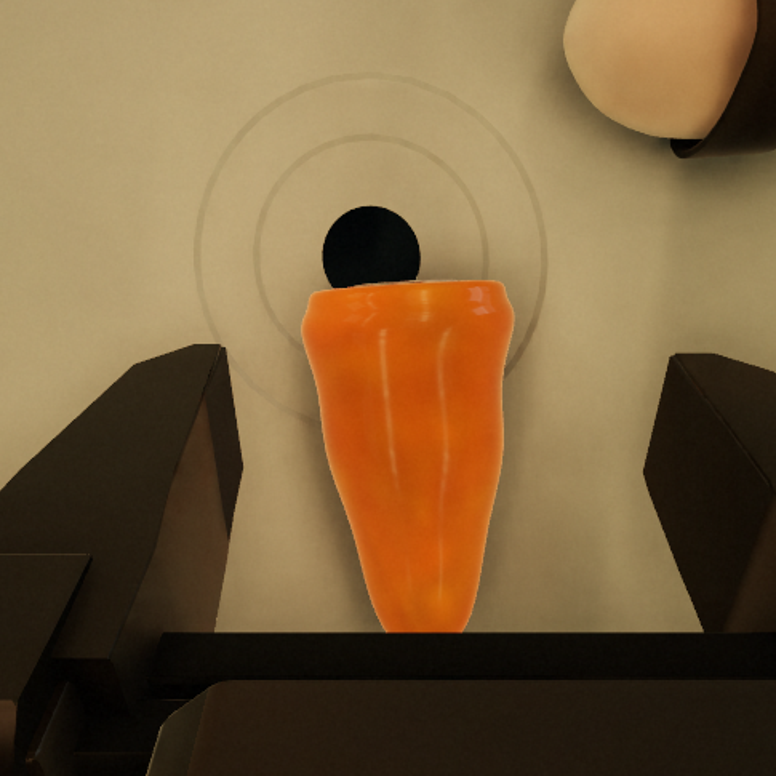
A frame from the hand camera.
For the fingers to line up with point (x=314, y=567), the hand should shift 2.1cm to the left.
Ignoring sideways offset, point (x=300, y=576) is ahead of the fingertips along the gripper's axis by 0.9cm.
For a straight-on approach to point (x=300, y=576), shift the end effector 2.4cm to the left and 4.2cm down.
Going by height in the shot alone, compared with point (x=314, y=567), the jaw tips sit higher.
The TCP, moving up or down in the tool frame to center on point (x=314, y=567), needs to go 4.1cm down.
